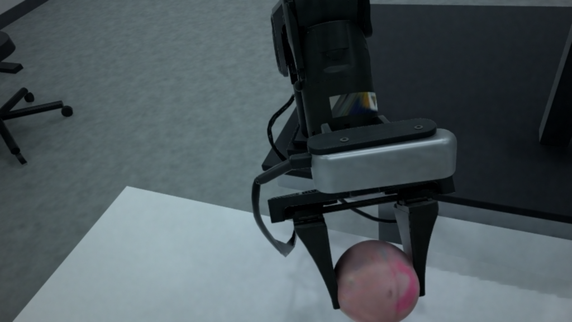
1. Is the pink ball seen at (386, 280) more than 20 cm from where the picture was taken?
Yes.
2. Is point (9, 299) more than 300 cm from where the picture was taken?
No.
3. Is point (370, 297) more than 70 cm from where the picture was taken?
No.
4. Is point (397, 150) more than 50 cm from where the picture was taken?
No.
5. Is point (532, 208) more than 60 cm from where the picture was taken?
No.
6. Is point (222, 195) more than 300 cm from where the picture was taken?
No.
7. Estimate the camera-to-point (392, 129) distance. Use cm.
26.9
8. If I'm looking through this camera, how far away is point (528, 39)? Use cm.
68.5
